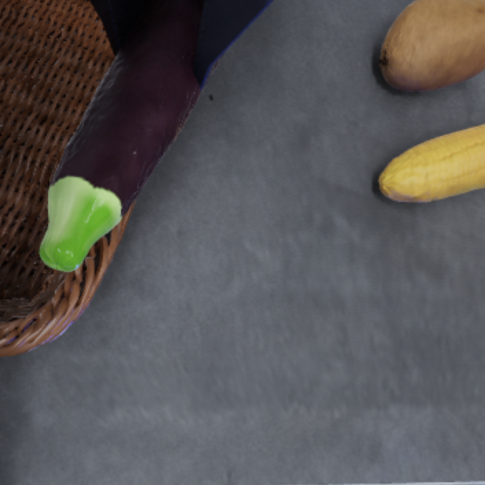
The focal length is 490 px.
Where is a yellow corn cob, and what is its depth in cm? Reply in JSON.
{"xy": [414, 182], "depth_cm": 28.8}
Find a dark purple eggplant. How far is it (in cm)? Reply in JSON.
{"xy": [160, 98], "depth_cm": 17.2}
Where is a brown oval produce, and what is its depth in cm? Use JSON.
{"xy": [438, 36], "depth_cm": 31.2}
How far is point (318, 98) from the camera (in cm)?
34.6
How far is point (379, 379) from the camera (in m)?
0.270
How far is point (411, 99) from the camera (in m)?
0.354
